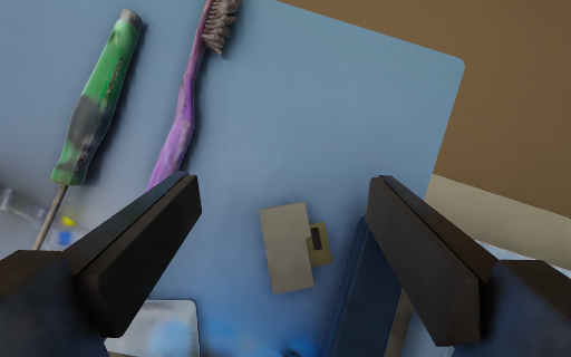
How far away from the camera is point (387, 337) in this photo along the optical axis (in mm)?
101

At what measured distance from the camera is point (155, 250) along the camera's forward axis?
0.050m

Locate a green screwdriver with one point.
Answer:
(107, 69)

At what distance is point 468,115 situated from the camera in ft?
0.411

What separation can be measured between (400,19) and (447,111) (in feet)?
0.190

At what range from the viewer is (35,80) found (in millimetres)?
124

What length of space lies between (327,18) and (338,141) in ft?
0.230

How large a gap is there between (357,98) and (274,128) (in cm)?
4.8

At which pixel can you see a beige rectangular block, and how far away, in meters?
(280, 231), 0.115 meters

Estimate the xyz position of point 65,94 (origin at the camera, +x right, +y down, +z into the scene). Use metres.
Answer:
(-0.118, -0.045, 0.124)

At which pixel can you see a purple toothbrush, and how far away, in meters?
(218,18), 0.116 meters

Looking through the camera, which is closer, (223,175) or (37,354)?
(37,354)

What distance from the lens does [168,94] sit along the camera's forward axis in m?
0.124

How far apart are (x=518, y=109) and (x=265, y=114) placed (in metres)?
0.138

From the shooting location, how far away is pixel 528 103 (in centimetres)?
12.6

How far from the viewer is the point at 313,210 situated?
0.120 meters

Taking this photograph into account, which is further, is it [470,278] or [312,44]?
[312,44]

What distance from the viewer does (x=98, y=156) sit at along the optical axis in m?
0.121

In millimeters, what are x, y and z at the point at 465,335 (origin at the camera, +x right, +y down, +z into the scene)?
(28, 24, 36)
